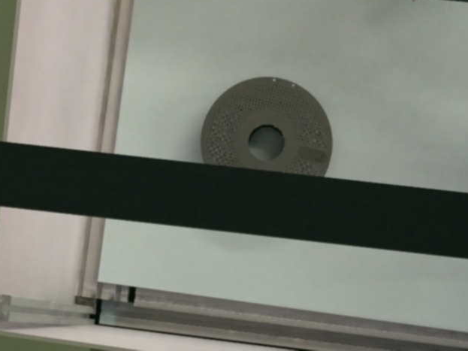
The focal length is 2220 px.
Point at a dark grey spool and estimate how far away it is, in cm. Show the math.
Pixel: (261, 93)
Endpoints: (205, 116), (331, 130)
Apparent span = √((331 − 205)² + (130 − 116)²) = 127 px
True span ≈ 19.2 cm
Distance = focal length × true span ÷ apparent span = 2220 × 19.2 ÷ 127 = 335.6 cm
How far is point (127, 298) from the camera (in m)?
3.455
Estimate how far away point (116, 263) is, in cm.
344.2
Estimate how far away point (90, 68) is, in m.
3.295
